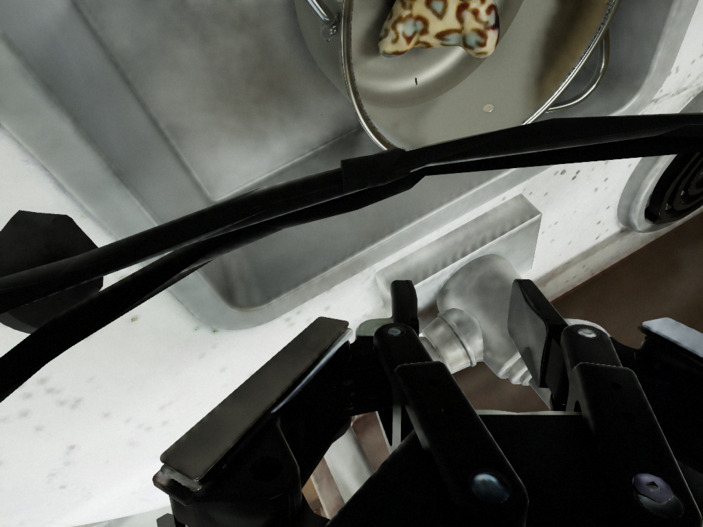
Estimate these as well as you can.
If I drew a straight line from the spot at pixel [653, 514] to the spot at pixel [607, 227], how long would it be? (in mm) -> Around 298 mm, point to point.
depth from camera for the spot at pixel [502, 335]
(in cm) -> I'd say 20.7 cm.
